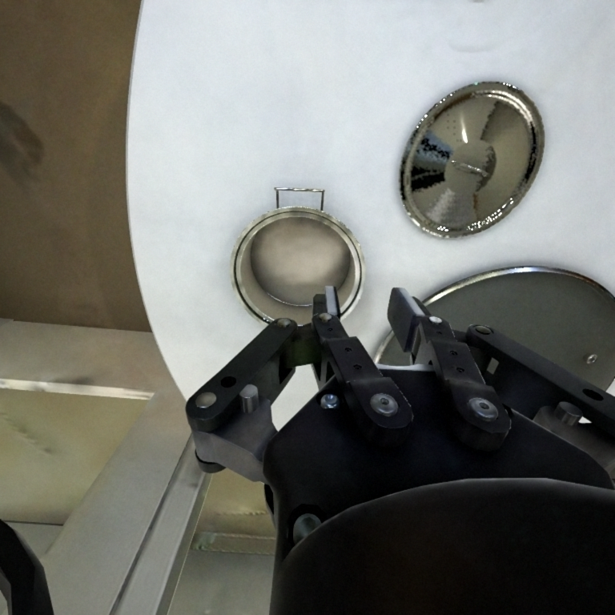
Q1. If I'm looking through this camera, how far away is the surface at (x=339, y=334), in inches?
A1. roughly 4.4 inches

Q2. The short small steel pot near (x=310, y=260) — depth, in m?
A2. roughly 0.232 metres

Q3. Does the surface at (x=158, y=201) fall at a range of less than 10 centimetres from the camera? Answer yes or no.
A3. no

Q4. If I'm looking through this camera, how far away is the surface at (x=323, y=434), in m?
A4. roughly 0.071 metres

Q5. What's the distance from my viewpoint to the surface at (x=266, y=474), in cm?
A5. roughly 6.5 centimetres

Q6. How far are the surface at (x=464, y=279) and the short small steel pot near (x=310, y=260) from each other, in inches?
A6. roughly 5.2 inches

